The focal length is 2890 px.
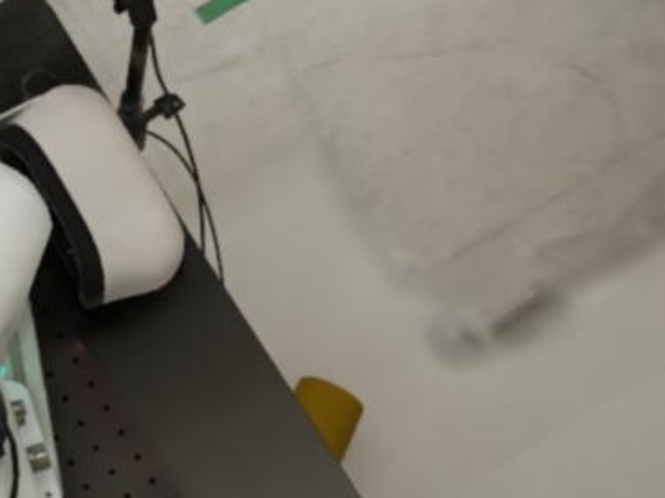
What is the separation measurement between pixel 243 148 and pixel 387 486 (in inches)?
17.08

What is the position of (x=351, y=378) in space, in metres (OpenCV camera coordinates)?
(0.022, 0.147, 3.297)

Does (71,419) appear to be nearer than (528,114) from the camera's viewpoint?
Yes

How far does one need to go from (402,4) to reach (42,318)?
107.8 centimetres

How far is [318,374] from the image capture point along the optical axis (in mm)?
3294

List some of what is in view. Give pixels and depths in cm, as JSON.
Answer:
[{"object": "headset", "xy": [145, 249], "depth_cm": 235.9}]

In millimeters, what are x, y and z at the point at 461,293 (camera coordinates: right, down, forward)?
(149, 51, 3343)

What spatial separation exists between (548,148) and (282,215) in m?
0.328

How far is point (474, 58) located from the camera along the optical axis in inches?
135.44

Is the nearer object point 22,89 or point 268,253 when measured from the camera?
point 22,89

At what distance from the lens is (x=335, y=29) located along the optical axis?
343.4 centimetres

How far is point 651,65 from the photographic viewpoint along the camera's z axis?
3461mm

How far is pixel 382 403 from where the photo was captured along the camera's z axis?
129.56 inches

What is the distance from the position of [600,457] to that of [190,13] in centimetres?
71.1

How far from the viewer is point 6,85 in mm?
2568

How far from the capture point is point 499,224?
337.5 cm

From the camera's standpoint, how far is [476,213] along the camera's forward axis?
11.079 ft

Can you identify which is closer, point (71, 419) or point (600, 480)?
point (71, 419)
